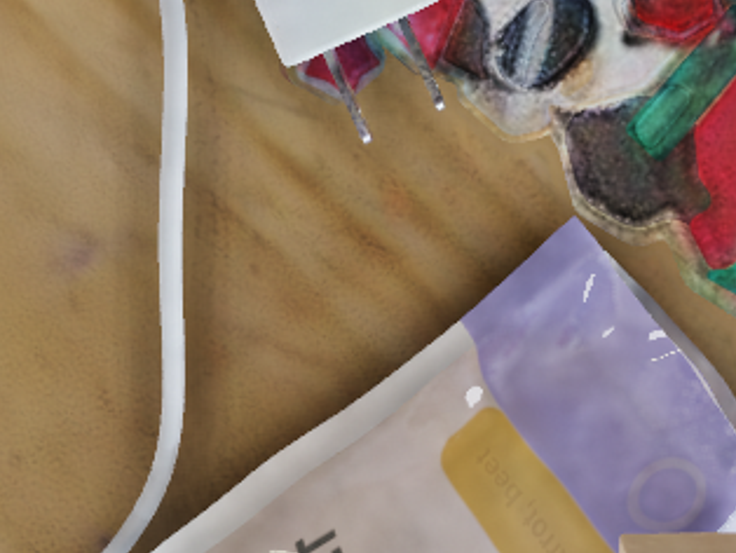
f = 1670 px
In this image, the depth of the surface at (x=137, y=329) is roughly 11.6in.
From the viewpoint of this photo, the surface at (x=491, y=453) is 10.7in away.
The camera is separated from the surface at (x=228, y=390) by 11.6in.
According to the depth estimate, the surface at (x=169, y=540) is 11.4in from the camera.
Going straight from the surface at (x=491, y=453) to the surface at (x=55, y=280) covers 3.2in.
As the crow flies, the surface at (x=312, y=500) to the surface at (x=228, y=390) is 1.0in.
